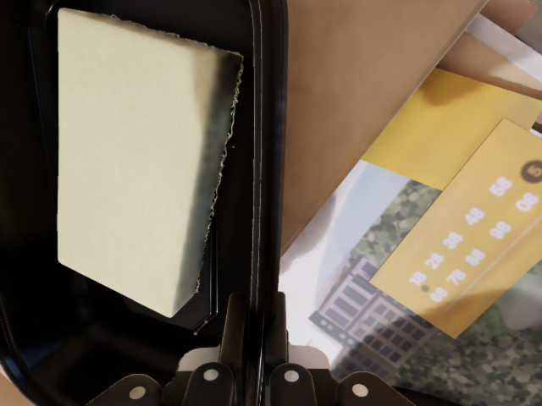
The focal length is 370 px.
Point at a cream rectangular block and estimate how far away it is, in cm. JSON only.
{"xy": [141, 145], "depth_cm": 13.9}
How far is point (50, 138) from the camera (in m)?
0.18
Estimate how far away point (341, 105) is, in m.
0.14
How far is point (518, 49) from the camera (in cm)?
14.7
